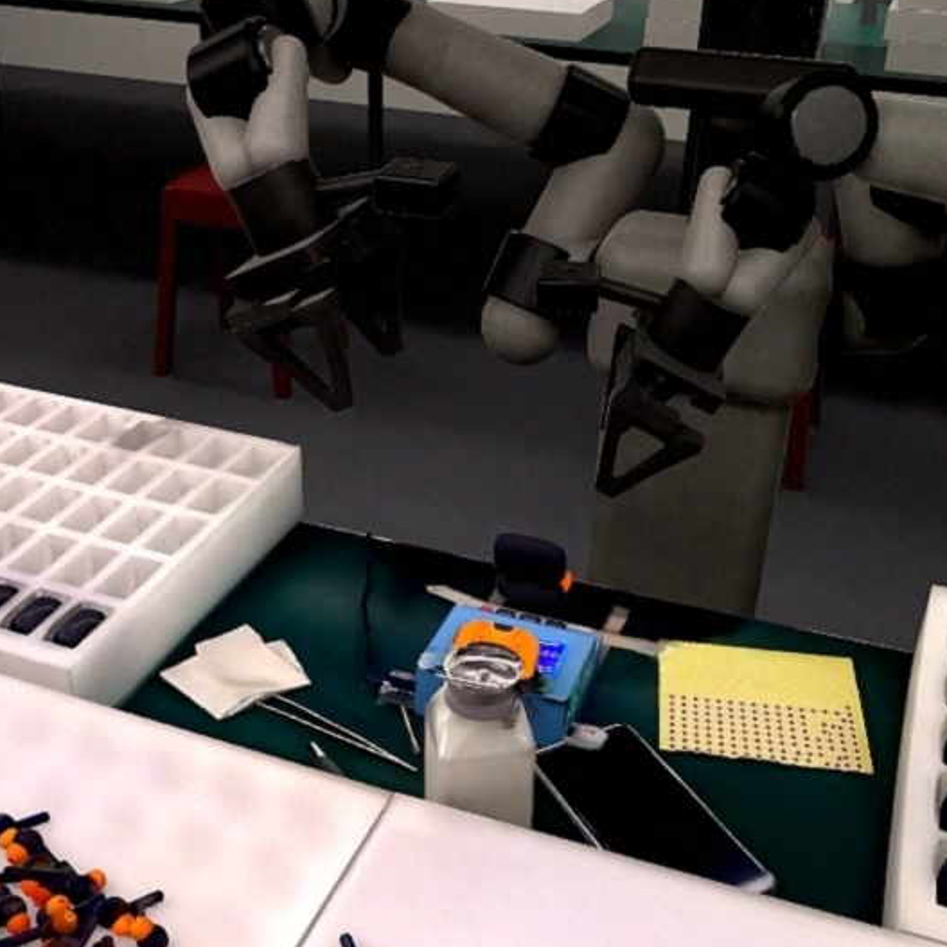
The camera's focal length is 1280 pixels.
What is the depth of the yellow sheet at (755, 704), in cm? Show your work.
Actual span ≈ 13.9 cm
Edges: (659, 695), (862, 716)
Span in pixels = √((862 − 659)² + (716 − 695)²) = 204 px
Depth = focal length × actual span / span in pixels = 1280 × 13.9 / 204 = 87.2 cm
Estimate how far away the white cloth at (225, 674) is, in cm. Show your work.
Actual span ≈ 8.6 cm
Edges: (181, 692), (290, 649)
Span in pixels = √((290 − 181)² + (692 − 649)²) = 117 px
Depth = focal length × actual span / span in pixels = 1280 × 8.6 / 117 = 94.1 cm
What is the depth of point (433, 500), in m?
2.65
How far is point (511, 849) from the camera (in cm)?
69.4
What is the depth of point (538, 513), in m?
2.62
